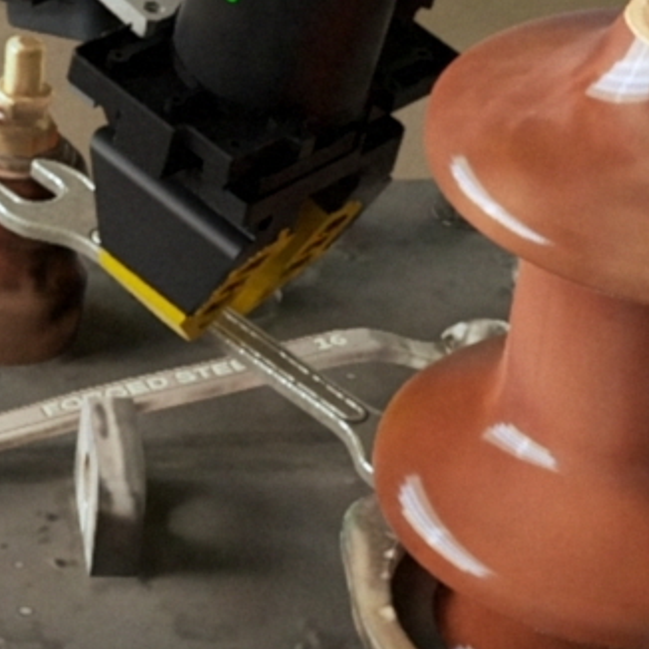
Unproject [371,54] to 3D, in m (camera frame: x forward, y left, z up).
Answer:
(1.084, -0.013, 0.075)

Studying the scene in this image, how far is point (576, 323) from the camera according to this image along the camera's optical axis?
1021 mm

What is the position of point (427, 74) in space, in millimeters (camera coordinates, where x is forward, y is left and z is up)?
(1120, -29, 71)

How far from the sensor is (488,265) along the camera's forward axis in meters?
1.347

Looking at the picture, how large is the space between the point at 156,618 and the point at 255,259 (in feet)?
0.401

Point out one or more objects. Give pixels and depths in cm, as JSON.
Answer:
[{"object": "silver open end wrench", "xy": [291, 379], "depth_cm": 114.0}, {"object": "brown ceramic insulator", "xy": [636, 476], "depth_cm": 103.8}, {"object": "grey metal lug", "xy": [112, 480], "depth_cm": 116.1}, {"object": "silver ring spanner", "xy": [10, 434], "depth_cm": 120.6}]

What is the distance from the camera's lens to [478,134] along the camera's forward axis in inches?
39.45

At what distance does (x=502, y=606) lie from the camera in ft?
3.396

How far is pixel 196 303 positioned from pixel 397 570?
0.096 metres

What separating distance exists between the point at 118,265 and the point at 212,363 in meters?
0.120

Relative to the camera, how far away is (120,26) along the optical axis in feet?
3.593

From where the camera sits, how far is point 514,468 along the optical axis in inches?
41.24

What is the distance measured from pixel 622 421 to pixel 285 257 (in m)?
0.149

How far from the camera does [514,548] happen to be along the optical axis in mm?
1036

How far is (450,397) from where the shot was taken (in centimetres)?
107.8
